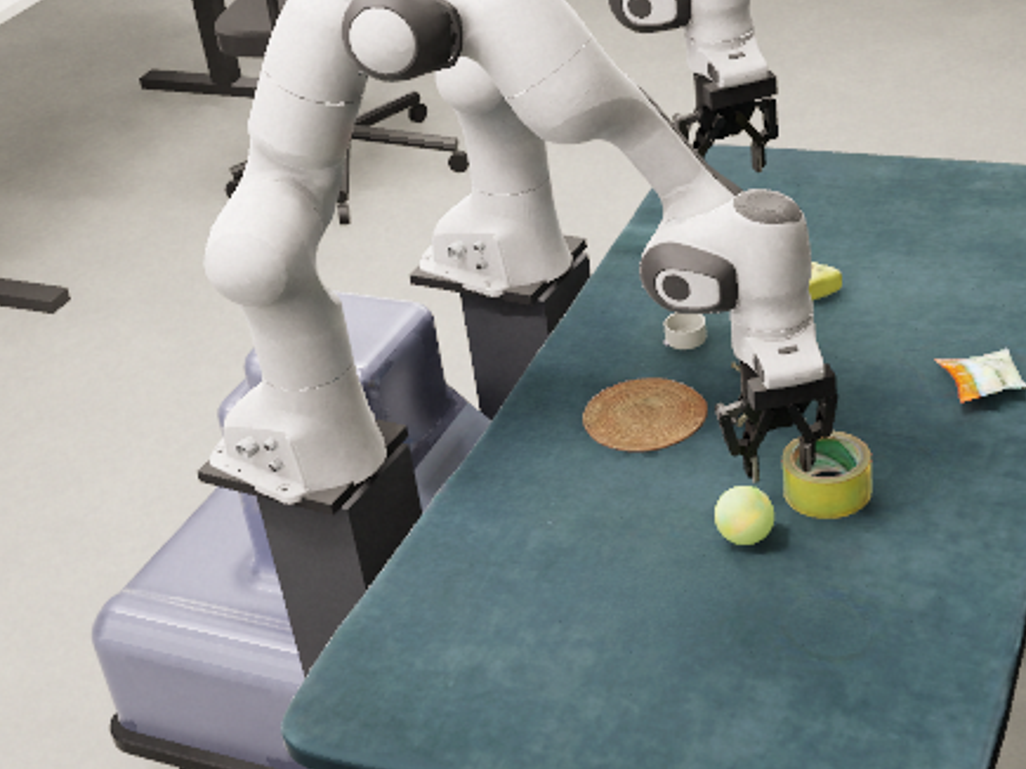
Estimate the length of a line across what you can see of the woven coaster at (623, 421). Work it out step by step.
True span ≈ 15.7 cm
Edges: (582, 424), (707, 406)
Span in pixels = √((707 - 582)² + (424 - 406)²) = 126 px
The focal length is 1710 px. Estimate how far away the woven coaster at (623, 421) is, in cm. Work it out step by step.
Depth = focal length · true span / span in pixels = 1710 · 15.7 / 126 = 213.1 cm
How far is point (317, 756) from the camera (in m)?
1.71
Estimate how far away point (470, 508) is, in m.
2.02
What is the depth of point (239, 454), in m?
2.08
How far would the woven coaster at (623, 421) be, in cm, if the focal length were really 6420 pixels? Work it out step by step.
Depth = focal length · true span / span in pixels = 6420 · 15.7 / 126 = 800.0 cm
